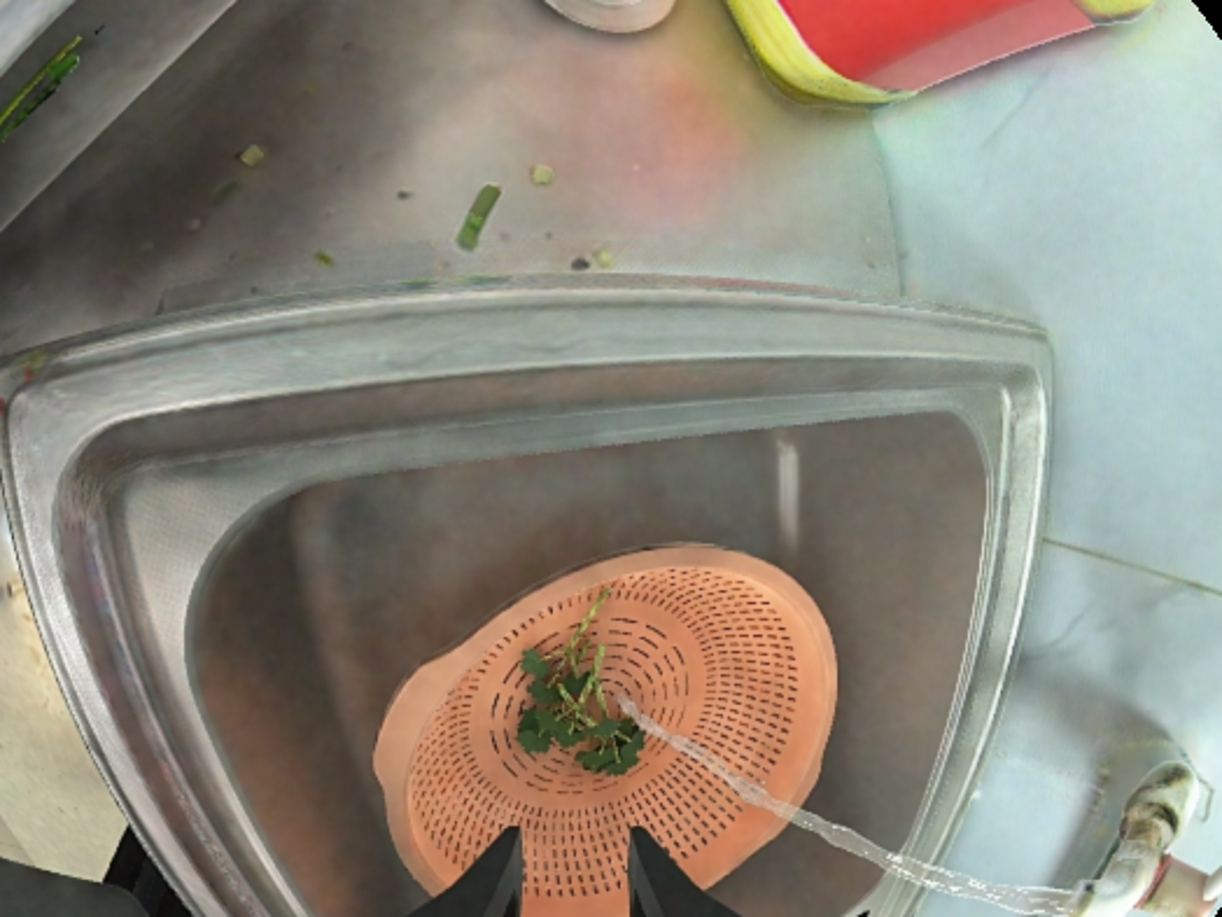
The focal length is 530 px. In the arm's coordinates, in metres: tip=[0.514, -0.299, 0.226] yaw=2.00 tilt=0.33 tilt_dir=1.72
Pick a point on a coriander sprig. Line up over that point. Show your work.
Coriander sprig: at (549, 722)
Spot straight below the gripper: (459, 554)
Error right in the picture ≈ 0.045 m
Error up in the picture ≈ -0.111 m
Picture right, in the arm's axes = (cos(yaw), sin(yaw)) = (cos(2.00), sin(2.00)) = (-0.416, 0.909)
Picture up, in the arm's axes = (-sin(yaw), cos(yaw)) = (-0.909, -0.416)
Move = error right · picture right + error up · picture up = 0.045 · (-0.416, 0.909) + (-0.111) · (-0.909, -0.416) = (0.082, 0.087) m
Goal = tip + move = (0.514, -0.299) + (0.082, 0.087) = (0.596, -0.212) m
Distance to move = √(0.082² + 0.087²) = 0.120 m
Lined up before moving (within 0.02 m)? 0.120 ≥ 0.02, so no
